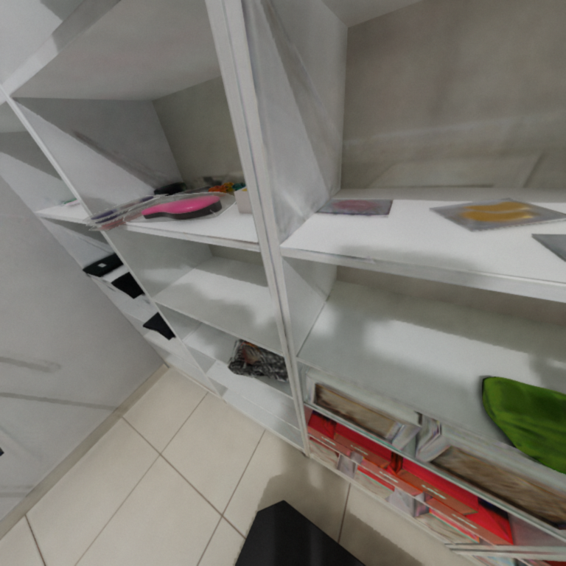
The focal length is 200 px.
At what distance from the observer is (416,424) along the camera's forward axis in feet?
1.16

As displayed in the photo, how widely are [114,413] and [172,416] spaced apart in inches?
12.57

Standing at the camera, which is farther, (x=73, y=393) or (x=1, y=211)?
(x=73, y=393)

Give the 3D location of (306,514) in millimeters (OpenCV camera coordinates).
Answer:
(91, 906, 777)

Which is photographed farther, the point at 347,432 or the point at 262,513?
the point at 262,513

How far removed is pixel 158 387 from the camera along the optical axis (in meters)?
1.27

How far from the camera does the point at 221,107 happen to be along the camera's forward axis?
0.46m

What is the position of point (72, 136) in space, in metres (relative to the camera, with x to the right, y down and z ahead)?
(-0.455, -0.316, 0.430)

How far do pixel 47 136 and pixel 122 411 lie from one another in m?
1.36

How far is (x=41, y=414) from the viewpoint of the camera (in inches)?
34.05

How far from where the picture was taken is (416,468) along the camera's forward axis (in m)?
0.49

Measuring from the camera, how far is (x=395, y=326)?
439 mm

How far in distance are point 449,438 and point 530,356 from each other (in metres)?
0.21

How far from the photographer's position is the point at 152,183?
1.912 feet

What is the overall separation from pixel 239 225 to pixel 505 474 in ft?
1.97

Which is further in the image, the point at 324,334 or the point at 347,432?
the point at 347,432

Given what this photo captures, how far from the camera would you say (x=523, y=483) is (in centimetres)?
31.6
